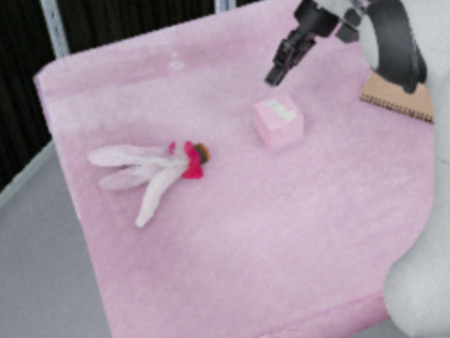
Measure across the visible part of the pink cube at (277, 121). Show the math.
Actual size ~ 8.9 cm
Edge pixels: (257, 130), (299, 112)
Size in pixels = sqrt((299 - 257)**2 + (130 - 112)**2) = 46 px
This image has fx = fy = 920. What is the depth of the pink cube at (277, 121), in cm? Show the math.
Distance = focal length * actual size / size in pixels = 920 * 8.9 / 46 = 178.0 cm
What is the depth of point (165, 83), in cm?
185.1
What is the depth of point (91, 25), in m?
2.382
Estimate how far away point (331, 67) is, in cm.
184.8
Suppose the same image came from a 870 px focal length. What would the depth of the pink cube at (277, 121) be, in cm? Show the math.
Distance = focal length * actual size / size in pixels = 870 * 8.9 / 46 = 168.3 cm
